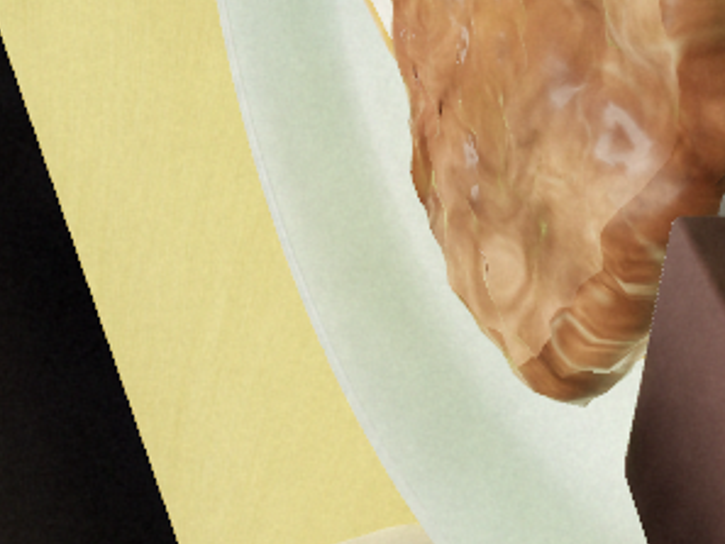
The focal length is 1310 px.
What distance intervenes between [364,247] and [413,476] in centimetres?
4.7

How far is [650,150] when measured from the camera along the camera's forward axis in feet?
0.440

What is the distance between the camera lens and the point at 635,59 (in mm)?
131

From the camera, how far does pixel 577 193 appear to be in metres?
0.143

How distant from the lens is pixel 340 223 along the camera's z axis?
0.804 feet

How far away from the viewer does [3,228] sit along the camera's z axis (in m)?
0.761

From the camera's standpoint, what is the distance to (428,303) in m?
0.239

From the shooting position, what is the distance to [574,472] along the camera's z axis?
0.210 meters

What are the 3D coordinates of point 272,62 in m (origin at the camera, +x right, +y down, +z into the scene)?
(-0.017, -0.040, 0.249)

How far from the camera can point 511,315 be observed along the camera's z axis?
0.163m

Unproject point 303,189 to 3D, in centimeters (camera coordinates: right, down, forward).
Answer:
(-1.1, -1.6, 24.6)

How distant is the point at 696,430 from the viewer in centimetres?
7.0

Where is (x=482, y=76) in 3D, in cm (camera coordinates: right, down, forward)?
(1.4, -2.3, 15.6)
